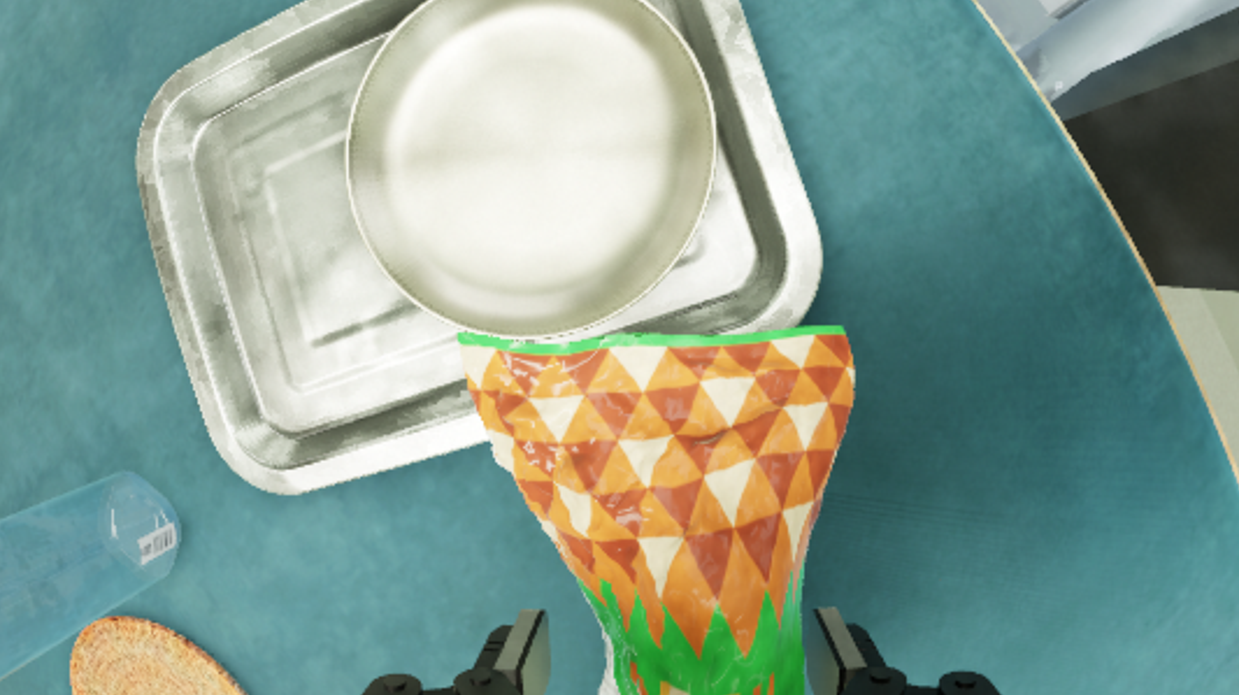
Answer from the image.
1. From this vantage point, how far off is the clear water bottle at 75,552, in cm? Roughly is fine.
approx. 21 centimeters
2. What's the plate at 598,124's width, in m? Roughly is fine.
approx. 0.14 meters
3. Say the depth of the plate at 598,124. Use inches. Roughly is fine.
approx. 10 inches
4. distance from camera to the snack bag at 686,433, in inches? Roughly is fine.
approx. 6 inches
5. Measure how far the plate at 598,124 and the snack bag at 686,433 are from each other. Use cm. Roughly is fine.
approx. 14 centimeters
